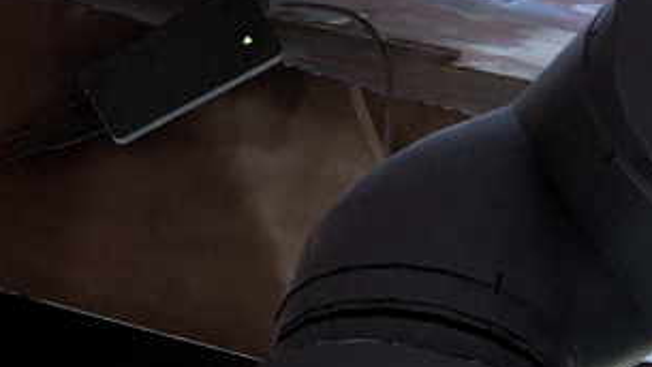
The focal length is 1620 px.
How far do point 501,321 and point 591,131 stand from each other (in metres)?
0.051

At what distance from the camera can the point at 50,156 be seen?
80.9 cm

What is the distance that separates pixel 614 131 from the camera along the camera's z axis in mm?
378

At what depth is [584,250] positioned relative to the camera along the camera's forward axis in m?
0.396

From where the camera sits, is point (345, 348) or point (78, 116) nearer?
point (345, 348)

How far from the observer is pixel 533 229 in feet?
1.279

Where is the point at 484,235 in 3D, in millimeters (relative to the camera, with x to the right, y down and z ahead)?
(37, 12, 383)

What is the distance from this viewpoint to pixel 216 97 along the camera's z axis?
32.15 inches

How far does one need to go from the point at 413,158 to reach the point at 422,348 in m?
0.064

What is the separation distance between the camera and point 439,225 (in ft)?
1.259

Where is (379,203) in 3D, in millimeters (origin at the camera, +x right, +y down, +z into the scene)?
(13, 5, 394)

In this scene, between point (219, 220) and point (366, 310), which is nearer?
point (366, 310)

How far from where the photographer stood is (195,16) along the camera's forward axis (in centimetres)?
78.8

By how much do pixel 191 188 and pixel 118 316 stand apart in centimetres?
7.3

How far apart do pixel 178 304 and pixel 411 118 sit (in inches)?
5.91

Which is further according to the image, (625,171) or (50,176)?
(50,176)

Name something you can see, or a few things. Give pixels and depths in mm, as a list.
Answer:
- black power brick (197, 52): 786 mm

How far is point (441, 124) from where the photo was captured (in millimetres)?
825
